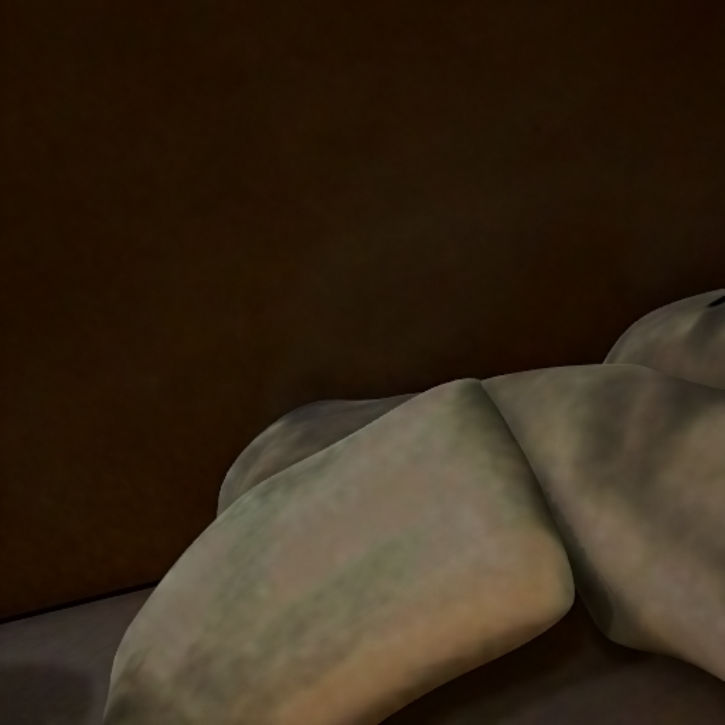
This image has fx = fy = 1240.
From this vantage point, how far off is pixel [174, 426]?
352 mm

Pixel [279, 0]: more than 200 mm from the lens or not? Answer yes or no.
yes

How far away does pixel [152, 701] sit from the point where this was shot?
228 mm

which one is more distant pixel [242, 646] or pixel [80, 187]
pixel [80, 187]

